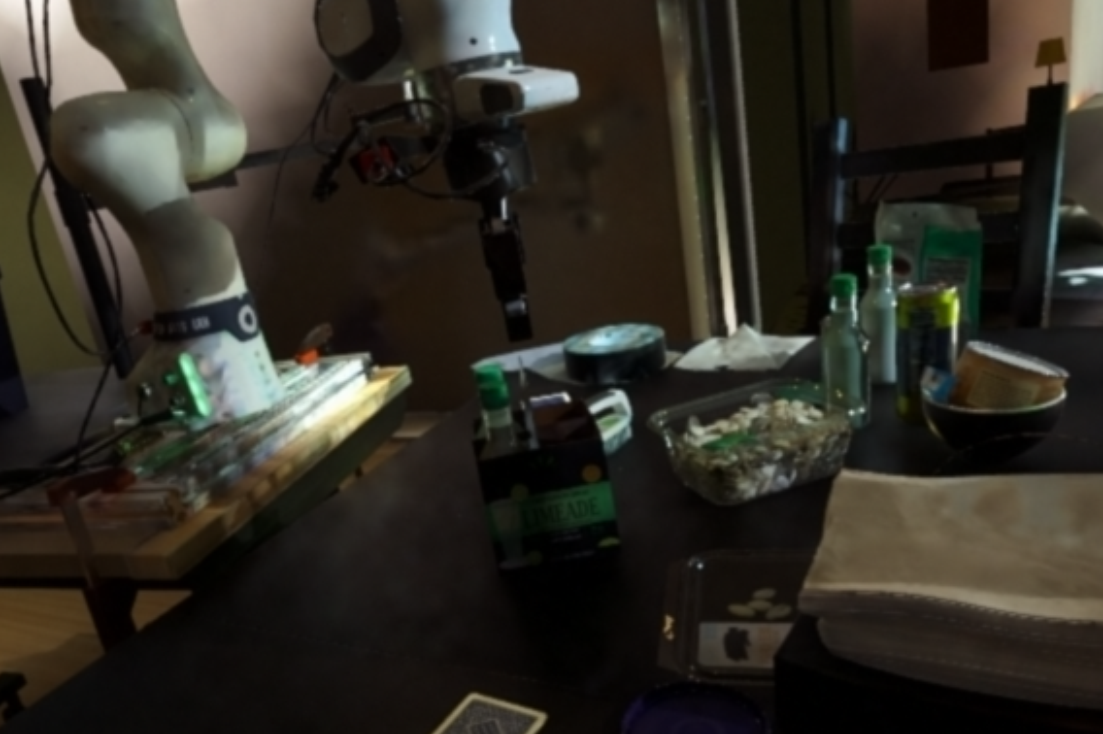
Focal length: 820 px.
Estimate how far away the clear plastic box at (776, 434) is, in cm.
76.3
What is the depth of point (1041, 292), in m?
1.348
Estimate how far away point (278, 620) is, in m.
0.724
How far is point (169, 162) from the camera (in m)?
0.919
